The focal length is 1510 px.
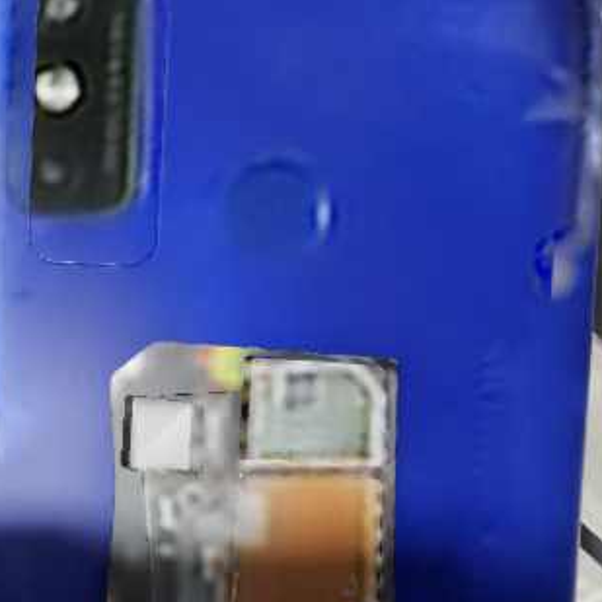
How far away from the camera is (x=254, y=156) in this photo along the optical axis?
0.583 feet

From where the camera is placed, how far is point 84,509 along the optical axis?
0.175 meters

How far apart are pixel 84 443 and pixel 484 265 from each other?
0.051 m

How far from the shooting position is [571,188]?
17.8 cm

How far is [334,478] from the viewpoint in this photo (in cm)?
17.4

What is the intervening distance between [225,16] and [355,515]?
6.0 cm

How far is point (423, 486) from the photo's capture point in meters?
0.176

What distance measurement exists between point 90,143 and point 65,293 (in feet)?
0.058

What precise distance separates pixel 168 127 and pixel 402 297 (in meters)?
0.034

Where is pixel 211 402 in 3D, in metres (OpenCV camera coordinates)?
(-0.010, 0.012, 0.175)

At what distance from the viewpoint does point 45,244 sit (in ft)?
0.579

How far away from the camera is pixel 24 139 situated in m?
0.178

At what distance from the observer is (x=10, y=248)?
0.177 metres

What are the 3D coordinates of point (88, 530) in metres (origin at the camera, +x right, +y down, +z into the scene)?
(-0.025, 0.027, 0.175)
